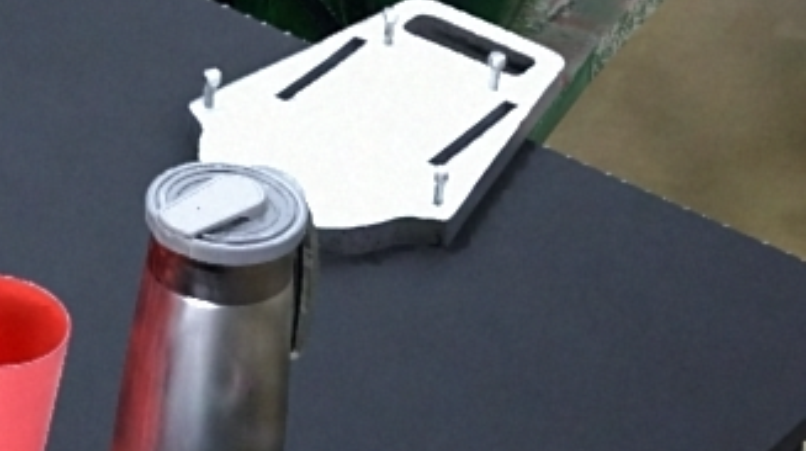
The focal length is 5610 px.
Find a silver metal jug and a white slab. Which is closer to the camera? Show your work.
Silver metal jug: at (225, 393), depth ≈ 299.7 cm
White slab: at (324, 114), depth ≈ 344.6 cm
Compare the depths: 299.7 < 344.6
Closer: silver metal jug
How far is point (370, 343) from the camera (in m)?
3.29
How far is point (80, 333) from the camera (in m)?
3.28
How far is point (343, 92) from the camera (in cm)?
346.8
